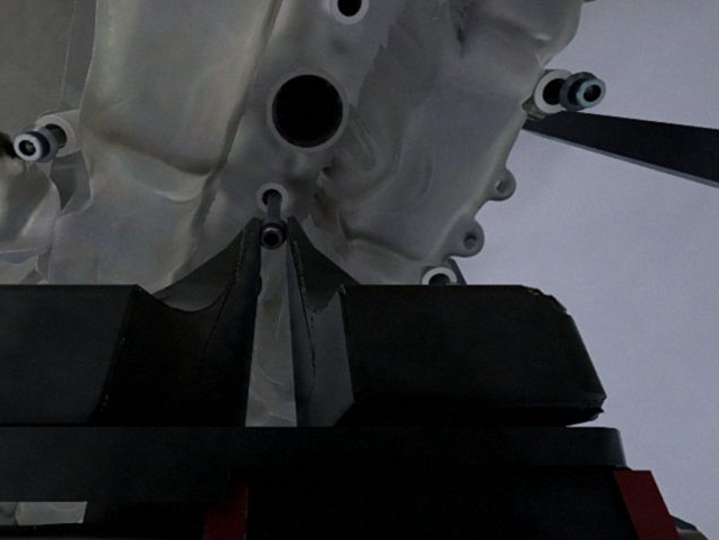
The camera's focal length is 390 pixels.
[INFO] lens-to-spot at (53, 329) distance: 3.0 cm
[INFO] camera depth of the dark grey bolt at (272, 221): 13.5 cm
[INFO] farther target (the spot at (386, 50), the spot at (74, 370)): the spot at (386, 50)
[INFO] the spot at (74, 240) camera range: 13.5 cm
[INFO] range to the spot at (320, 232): 16.2 cm
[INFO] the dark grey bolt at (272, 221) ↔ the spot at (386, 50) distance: 7.7 cm
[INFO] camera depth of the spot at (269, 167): 15.8 cm
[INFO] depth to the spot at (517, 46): 12.6 cm
